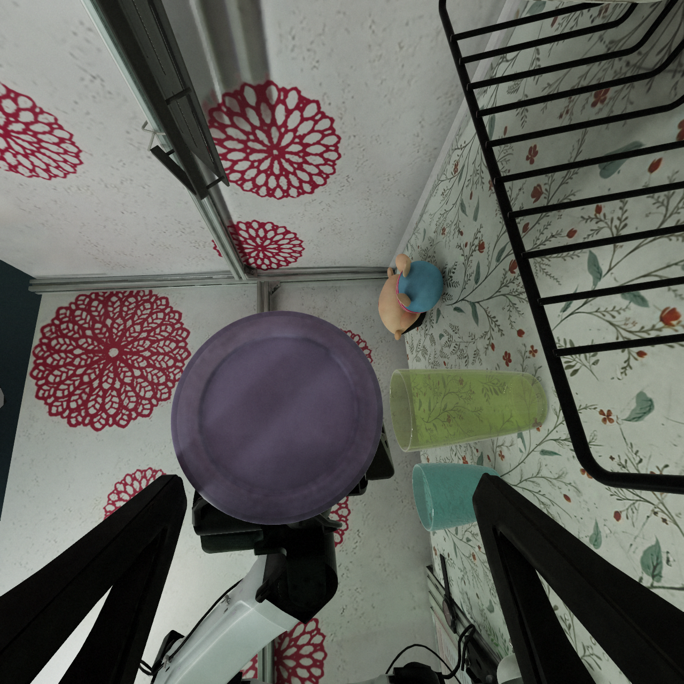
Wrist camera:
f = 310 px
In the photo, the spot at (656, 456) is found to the right of the gripper.
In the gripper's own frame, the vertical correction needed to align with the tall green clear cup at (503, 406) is 106 mm down.
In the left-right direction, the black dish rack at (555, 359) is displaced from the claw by 97 mm to the right.
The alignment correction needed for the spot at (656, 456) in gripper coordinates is 216 mm to the right and 81 mm down.
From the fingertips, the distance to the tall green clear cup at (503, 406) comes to 252 mm.
